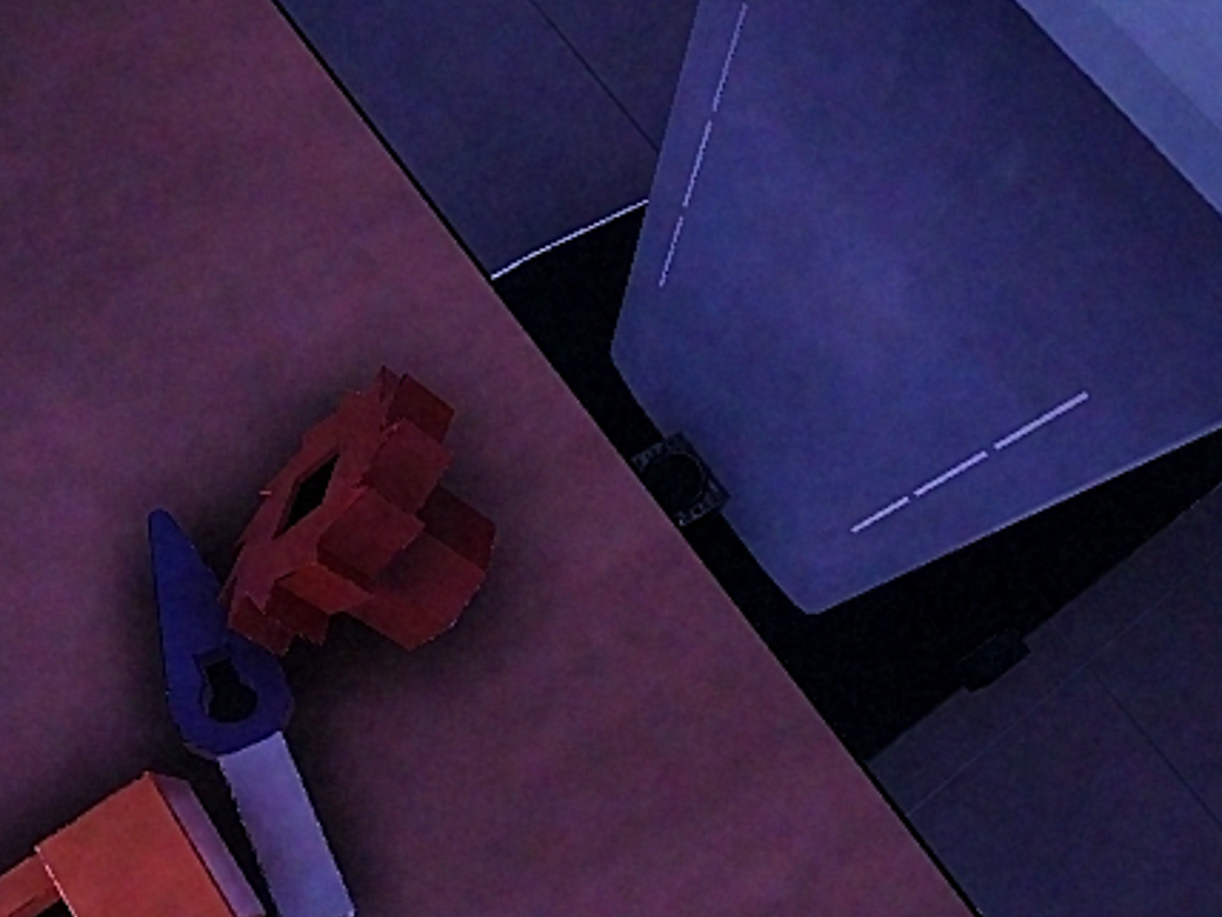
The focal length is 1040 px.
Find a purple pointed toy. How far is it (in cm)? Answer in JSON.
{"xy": [264, 749], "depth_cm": 12.7}
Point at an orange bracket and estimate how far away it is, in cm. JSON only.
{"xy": [124, 858], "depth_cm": 11.2}
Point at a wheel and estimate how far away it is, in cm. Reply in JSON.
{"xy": [381, 558], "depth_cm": 11.7}
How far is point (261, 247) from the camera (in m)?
0.163
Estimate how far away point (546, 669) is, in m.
0.145
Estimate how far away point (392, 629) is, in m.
0.130
